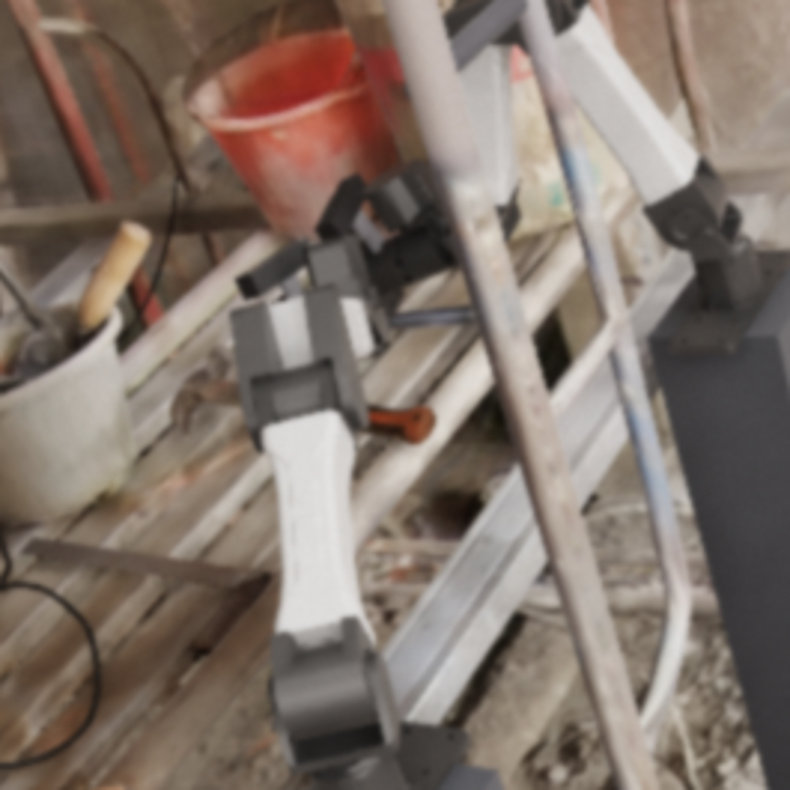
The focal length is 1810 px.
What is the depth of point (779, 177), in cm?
217.7
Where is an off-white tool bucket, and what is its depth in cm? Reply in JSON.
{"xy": [84, 412], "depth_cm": 186.3}
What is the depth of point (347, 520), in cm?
139.6
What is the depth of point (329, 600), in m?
1.313
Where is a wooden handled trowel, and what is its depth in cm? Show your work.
Location: (129, 239)
Opposite edges: (74, 337), (140, 227)
Size in pixels = sqrt((140 - 74)**2 + (337 - 227)**2) = 128 px
Physical size ~ 13.9 cm
Distance from the camera = focal length * physical size / size in pixels = 1810 * 13.9 / 128 = 196.6 cm
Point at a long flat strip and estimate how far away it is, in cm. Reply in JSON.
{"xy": [234, 579], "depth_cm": 169.3}
